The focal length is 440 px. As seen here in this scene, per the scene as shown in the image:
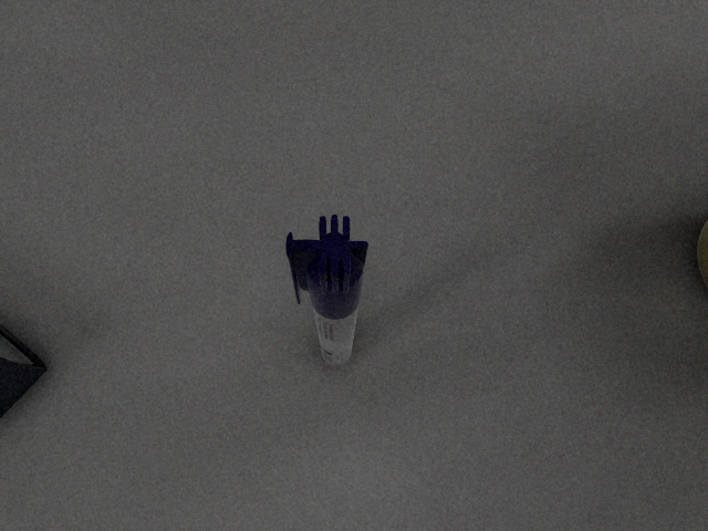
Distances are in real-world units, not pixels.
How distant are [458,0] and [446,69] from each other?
7.0 cm

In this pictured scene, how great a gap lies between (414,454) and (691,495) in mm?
130

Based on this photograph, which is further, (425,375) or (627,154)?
(627,154)

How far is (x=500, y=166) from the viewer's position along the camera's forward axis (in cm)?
26.8

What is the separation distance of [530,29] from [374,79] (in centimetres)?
12.5

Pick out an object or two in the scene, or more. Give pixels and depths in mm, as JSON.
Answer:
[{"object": "white marker", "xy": [341, 343], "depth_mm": 165}]

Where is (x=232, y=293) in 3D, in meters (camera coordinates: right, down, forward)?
(-0.064, 0.015, 0.231)

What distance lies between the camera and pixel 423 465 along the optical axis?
0.203 m

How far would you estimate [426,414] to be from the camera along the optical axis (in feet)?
0.694

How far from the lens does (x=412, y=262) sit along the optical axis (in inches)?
9.51

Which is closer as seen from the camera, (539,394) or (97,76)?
(539,394)

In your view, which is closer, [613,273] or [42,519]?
[42,519]

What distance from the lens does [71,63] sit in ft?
0.944

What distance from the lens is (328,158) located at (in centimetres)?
26.6

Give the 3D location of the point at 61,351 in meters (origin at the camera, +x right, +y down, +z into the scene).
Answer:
(-0.146, 0.043, 0.217)

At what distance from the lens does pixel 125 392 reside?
0.211 m

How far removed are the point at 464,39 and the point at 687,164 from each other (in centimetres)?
16.7

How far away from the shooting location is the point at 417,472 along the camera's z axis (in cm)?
20.1
